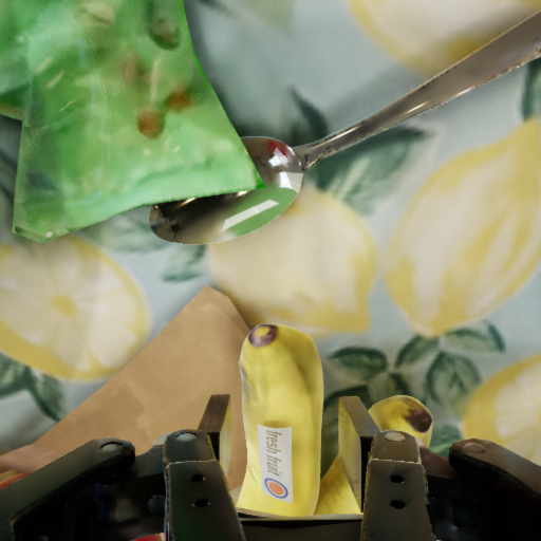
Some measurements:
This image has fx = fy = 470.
How much distance separates the camera from the spoon at pixel (x=206, y=211)? Use a full sentence.
=> From where the picture was taken, the spoon at pixel (x=206, y=211) is about 7.4 inches away.
The spot at pixel (x=452, y=283) or the spot at pixel (x=364, y=100): which one is farther away from the camera? Use a full sentence.
=> Between the spot at pixel (x=452, y=283) and the spot at pixel (x=364, y=100), the object deeper in the scene is the spot at pixel (x=452, y=283).
Could you estimate how far the spot at pixel (x=60, y=290) is from the camera? Use a full sentence.
=> From the lens, the spot at pixel (x=60, y=290) is about 8.2 inches away.
depth from camera for the spot at pixel (x=92, y=151)
Use a full sentence.
=> From where the picture was taken, the spot at pixel (x=92, y=151) is about 6.5 inches away.
Which of the spot at pixel (x=140, y=528) and the spot at pixel (x=198, y=199) is the camera farther from? Use a full sentence.
=> Between the spot at pixel (x=198, y=199) and the spot at pixel (x=140, y=528), the one that lies farther from the camera is the spot at pixel (x=198, y=199).
